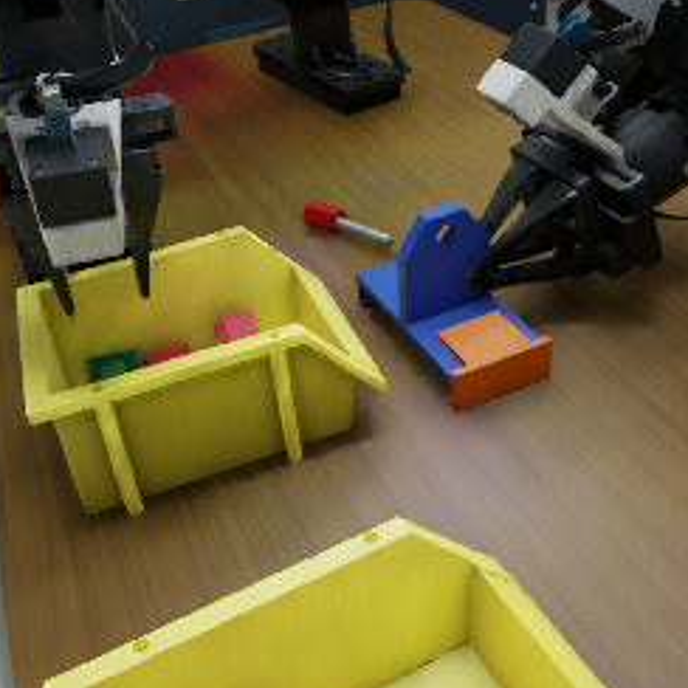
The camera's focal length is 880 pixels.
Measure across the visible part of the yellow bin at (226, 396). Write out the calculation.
Physical size: about 12.9 cm
Opposite edges: (156, 251), (228, 467)
Size in the image = sqrt((228 - 156)^2 + (467 - 251)^2) = 228 px
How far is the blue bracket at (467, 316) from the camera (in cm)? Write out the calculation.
Physical size: about 10.5 cm
Opposite edges: (403, 243), (528, 386)
Size in the image = sqrt((528 - 403)^2 + (386 - 243)^2) = 190 px
Depth = focal length * physical size / size in the image = 880 * 10.5 / 190 = 48.6 cm
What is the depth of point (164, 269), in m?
0.503
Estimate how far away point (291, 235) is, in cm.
66.0
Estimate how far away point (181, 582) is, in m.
0.405
